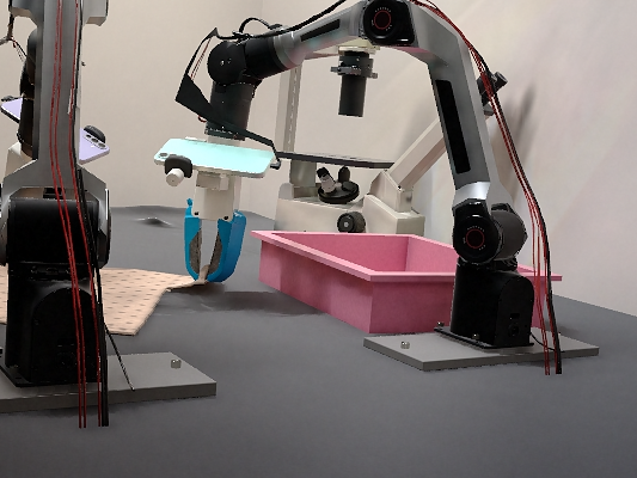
the point at x=607, y=259/the point at x=29, y=182 closer to camera - The point at x=29, y=182.
estimated depth of the point at x=489, y=306 - 44.0 inches.
the point at x=181, y=224 distance from lens - 84.4 inches.
distance from the tub at pixel x=416, y=267 to the point at x=489, y=306 - 19.0 inches.
the tub at pixel x=416, y=267 depth from viewpoint - 62.9 inches.
less depth (the point at x=55, y=379 vs the point at x=448, y=281) - The point at x=55, y=379.
distance camera to the point at x=12, y=304 - 33.0 inches.
